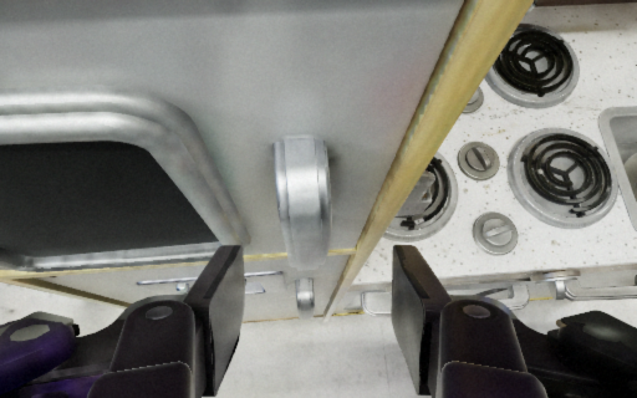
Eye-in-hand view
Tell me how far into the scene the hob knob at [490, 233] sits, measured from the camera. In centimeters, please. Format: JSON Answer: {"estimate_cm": 48.9}
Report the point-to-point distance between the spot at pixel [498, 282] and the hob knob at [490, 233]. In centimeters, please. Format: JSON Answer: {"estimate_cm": 13.8}
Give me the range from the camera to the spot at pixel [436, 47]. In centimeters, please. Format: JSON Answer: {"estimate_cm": 10.4}
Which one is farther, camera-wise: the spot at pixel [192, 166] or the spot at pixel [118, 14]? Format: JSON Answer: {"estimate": "spot at pixel [192, 166]"}
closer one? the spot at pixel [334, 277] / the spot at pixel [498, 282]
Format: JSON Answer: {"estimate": "spot at pixel [334, 277]"}
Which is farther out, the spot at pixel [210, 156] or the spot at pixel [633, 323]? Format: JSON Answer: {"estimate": "spot at pixel [633, 323]"}
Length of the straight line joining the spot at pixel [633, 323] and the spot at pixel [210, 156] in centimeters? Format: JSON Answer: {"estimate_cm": 123.8}
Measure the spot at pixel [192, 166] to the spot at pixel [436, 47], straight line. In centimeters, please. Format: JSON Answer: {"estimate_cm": 8.4}
